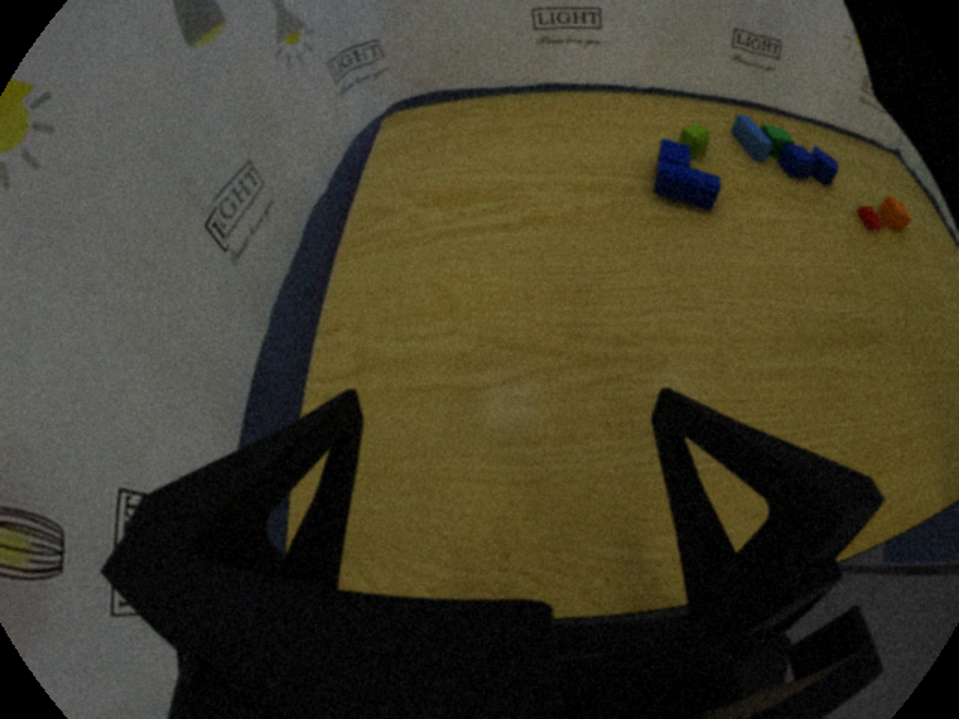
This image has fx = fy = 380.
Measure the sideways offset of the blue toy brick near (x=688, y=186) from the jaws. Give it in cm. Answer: Right: 19.0 centimeters
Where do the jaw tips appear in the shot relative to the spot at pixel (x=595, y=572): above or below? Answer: Above
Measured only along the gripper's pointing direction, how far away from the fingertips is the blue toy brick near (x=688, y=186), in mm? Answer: 249 millimeters
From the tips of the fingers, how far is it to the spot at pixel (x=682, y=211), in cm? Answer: 31.8 centimeters
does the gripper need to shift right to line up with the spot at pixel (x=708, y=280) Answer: Yes
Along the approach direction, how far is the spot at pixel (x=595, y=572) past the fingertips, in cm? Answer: 0.8 centimeters
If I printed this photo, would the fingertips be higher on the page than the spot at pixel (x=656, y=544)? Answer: Yes
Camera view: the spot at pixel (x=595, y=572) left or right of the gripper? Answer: Right
